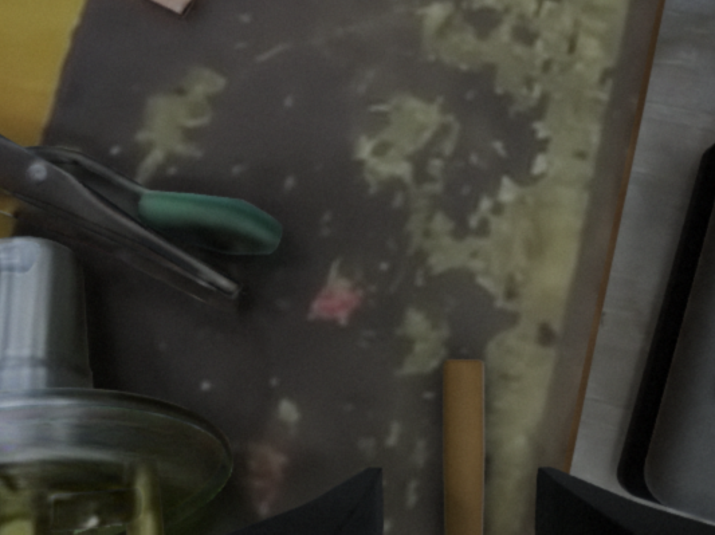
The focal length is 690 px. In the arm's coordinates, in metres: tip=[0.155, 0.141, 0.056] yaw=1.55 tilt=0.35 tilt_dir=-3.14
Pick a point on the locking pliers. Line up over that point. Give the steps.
Locking pliers: pixel (48, 195)
Going straight down, the gripper lands at: (454, 478)
Gap right in the picture ≈ -0.086 m
Gap up in the picture ≈ 0.059 m
Picture right, in the arm's axes = (cos(yaw), sin(yaw)) = (cos(1.55), sin(1.55)) = (0.021, 1.000)
Picture up, in the arm's axes = (-sin(yaw), cos(yaw)) = (-1.000, 0.021)
Move = gap right × picture right + gap up × picture up = -0.086 × (0.021, 1.000) + 0.059 × (-1.000, 0.021) = (-0.061, -0.085) m
Goal = tip + move = (0.155, 0.141) + (-0.061, -0.085) = (0.094, 0.056) m
Length of the move = √((-0.061)² + (-0.085)²) = 0.105 m
Lined up already (within 0.02 m)? 0.105 ≥ 0.02, so no
